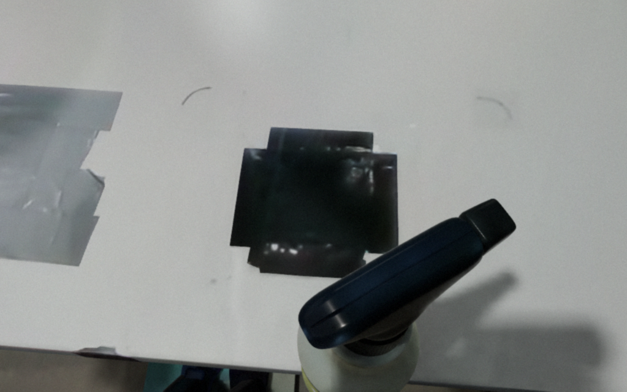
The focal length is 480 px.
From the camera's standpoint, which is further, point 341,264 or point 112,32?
point 112,32

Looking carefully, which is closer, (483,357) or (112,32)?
(483,357)

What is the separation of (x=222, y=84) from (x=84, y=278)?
0.234m

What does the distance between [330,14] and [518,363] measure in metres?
0.411

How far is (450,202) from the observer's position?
1.464ft

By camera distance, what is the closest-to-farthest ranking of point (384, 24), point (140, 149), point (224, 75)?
1. point (140, 149)
2. point (224, 75)
3. point (384, 24)

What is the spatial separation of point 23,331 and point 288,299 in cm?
21.9

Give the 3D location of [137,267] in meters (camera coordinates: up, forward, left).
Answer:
(-0.063, 0.417, 0.153)

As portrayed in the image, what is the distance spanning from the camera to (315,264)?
418 millimetres

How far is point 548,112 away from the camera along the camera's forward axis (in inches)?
19.40

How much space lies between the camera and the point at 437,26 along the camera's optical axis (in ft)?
1.792

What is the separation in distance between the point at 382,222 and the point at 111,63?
0.340m

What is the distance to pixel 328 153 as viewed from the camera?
46.9cm

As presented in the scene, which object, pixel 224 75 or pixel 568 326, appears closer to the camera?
pixel 568 326

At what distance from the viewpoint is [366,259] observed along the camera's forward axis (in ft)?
1.380

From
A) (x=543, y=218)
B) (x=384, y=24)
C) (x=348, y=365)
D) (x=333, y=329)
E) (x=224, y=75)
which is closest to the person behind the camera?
(x=333, y=329)

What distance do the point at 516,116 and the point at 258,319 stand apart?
1.076 feet

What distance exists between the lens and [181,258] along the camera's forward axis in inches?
16.56

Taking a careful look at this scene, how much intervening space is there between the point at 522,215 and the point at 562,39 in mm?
234

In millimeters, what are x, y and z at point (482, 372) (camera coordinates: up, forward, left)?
(-140, 379, -134)

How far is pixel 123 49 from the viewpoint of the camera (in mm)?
529

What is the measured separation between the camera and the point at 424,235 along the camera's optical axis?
16.6 cm

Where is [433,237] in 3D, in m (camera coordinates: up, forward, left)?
(-0.014, 0.165, -0.041)
